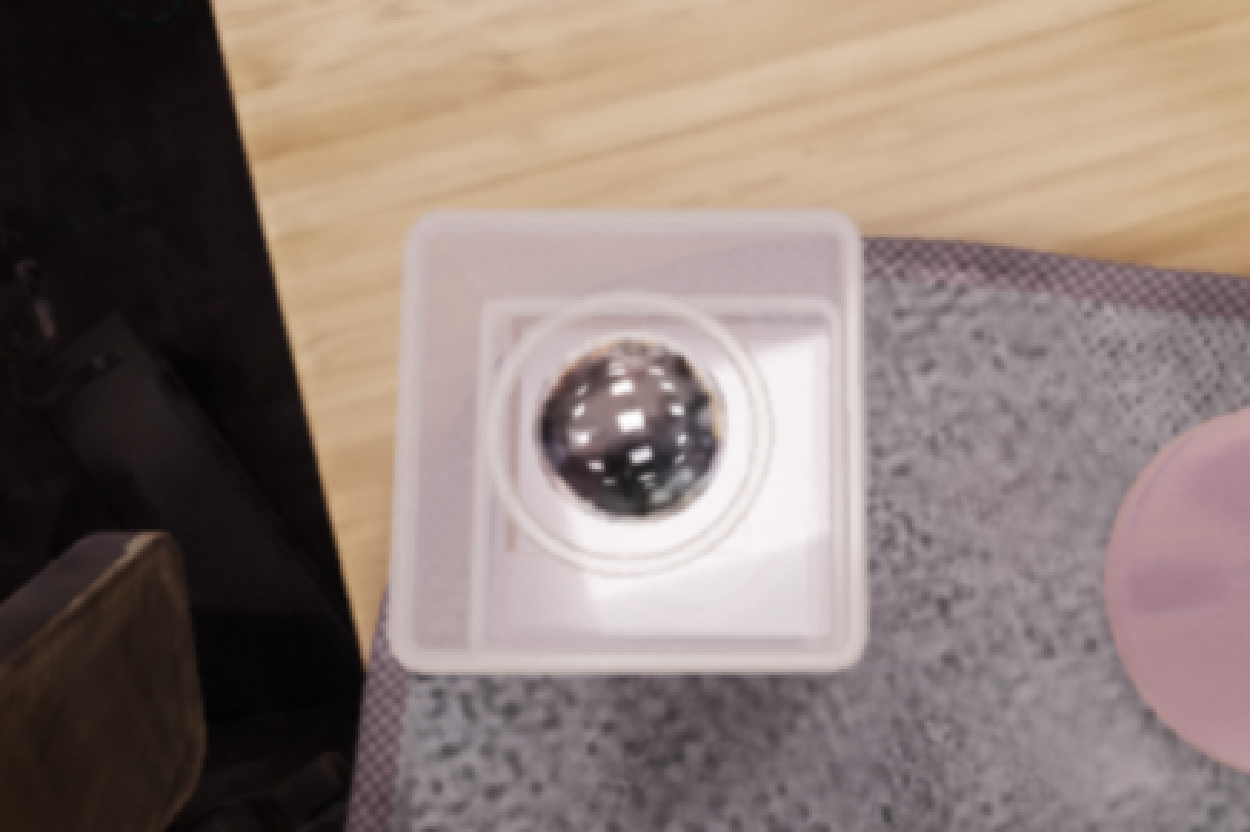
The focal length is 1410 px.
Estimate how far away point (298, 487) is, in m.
1.03
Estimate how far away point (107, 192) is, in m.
1.06
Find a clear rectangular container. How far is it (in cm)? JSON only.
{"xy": [604, 493], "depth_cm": 12.4}
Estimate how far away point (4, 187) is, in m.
1.06
